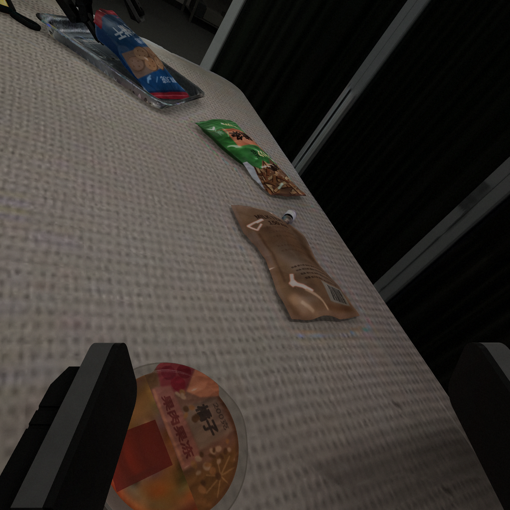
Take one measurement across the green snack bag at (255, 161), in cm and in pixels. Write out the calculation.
Physical size ~ 19.4 cm
Endpoints: (211, 119), (291, 196)
Size in the image = sqrt((291 - 211)**2 + (196 - 119)**2) = 111 px
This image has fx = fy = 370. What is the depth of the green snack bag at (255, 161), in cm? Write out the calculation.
Distance = focal length * physical size / size in the image = 370 * 19.4 / 111 = 64.7 cm
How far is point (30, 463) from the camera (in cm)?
6.8
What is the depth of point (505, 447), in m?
0.077
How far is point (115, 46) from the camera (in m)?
0.601
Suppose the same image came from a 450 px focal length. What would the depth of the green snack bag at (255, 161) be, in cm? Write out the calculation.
Distance = focal length * physical size / size in the image = 450 * 19.4 / 111 = 78.6 cm
